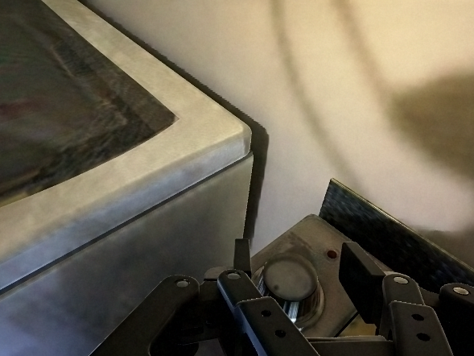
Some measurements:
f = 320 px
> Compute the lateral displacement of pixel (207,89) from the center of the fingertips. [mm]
58 to the left
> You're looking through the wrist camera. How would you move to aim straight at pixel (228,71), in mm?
36 to the left and 110 up
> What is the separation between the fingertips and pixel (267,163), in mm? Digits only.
149
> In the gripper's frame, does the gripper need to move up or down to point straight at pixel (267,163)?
up
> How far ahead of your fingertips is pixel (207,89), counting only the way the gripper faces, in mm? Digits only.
183
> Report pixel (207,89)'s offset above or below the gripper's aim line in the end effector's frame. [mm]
98 up
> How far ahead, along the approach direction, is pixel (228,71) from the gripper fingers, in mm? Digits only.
145
